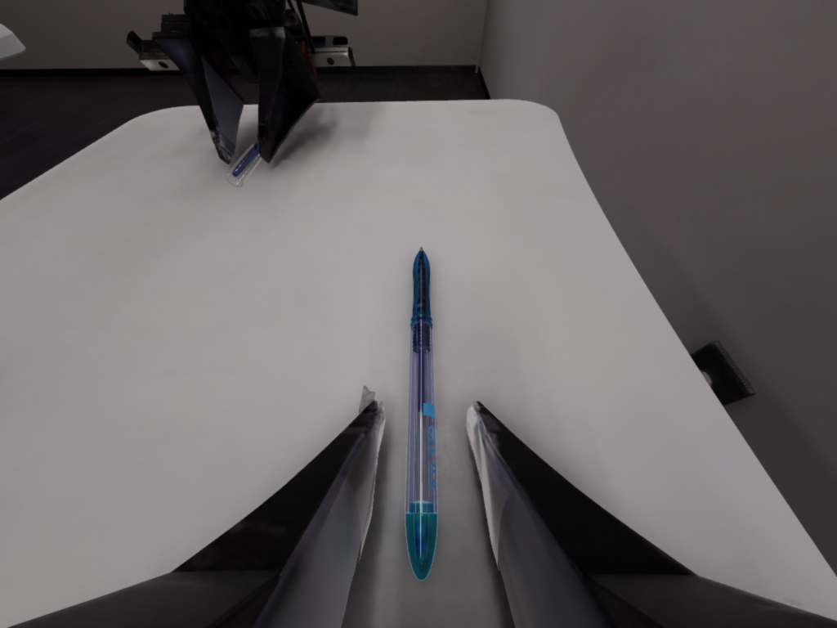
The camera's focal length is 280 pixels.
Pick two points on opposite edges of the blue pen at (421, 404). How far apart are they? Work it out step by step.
Physical span ≈ 13.1 cm
Endpoints: (421, 246), (421, 580)
Apparent span = 580 - 246 = 334 px
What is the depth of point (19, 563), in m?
0.084
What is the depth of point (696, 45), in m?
0.471
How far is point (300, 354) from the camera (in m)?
0.125
